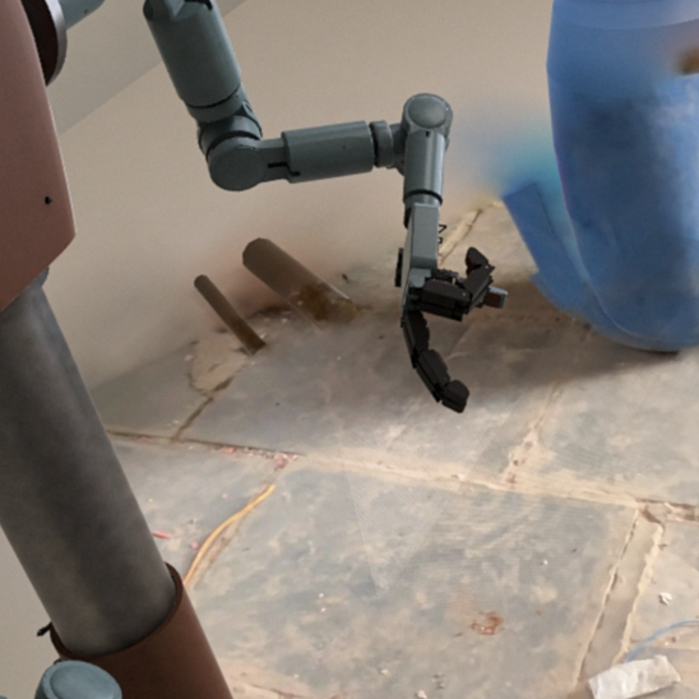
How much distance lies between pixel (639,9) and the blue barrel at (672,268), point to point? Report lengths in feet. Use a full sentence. The distance separating pixel (639,9) and the blue barrel at (672,268) is roughly 2.0 ft.
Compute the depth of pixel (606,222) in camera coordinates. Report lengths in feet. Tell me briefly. The photo places pixel (606,222) at a depth of 9.0 ft.
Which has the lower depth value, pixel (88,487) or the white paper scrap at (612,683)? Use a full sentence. Out of pixel (88,487) and the white paper scrap at (612,683), closest to the camera is pixel (88,487).
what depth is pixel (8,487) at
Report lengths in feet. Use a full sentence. Relative to the camera, pixel (8,487) sits at a depth of 3.8 ft.
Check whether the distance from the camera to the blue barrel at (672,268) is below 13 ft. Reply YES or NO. YES
